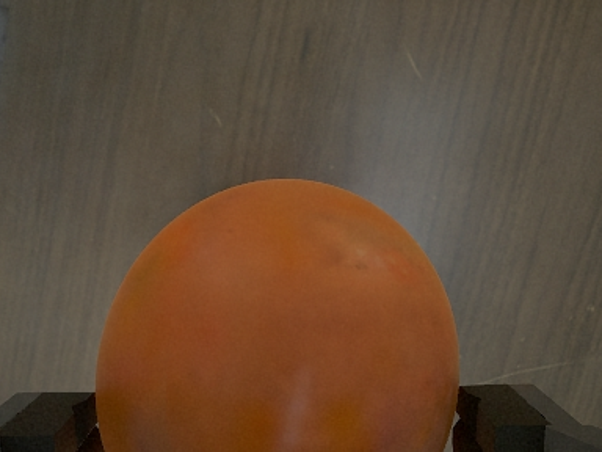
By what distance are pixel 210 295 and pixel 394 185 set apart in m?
0.140

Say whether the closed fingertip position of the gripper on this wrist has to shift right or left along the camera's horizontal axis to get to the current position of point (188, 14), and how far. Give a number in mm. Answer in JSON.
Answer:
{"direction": "left", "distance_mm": 44}

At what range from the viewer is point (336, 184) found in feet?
0.632

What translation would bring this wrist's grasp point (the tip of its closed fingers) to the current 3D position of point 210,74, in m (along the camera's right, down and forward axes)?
(-0.035, -0.105, 0.098)

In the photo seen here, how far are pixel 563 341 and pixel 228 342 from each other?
195 millimetres

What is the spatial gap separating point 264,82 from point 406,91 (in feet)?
0.204

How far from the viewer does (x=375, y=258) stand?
74 millimetres

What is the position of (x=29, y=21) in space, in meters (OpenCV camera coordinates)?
(-0.116, -0.087, 0.185)

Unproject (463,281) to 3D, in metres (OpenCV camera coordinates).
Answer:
(0.075, 0.026, 0.198)

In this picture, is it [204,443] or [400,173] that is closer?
[204,443]

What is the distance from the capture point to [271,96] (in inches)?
7.40

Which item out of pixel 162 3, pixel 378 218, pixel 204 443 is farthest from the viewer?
pixel 162 3

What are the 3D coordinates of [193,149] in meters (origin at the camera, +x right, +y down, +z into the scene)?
(-0.047, -0.034, 0.191)

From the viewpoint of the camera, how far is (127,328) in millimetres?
73

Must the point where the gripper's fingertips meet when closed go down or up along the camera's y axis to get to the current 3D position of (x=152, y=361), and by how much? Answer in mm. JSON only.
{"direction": "up", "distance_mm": 18}

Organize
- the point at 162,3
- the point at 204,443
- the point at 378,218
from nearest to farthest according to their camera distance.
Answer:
the point at 204,443 < the point at 378,218 < the point at 162,3

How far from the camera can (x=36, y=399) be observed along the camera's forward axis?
79mm

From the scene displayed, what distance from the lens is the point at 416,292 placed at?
7.6 centimetres

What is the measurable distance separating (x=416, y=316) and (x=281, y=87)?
0.140 metres

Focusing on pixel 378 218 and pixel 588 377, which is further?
pixel 588 377

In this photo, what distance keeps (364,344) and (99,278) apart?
16.7 cm

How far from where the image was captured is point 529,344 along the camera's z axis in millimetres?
201

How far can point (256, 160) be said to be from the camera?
191 millimetres

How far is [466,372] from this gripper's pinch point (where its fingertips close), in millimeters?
144

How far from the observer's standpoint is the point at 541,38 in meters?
0.184

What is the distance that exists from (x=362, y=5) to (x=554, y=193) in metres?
0.118

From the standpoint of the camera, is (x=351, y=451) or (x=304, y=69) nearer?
(x=351, y=451)
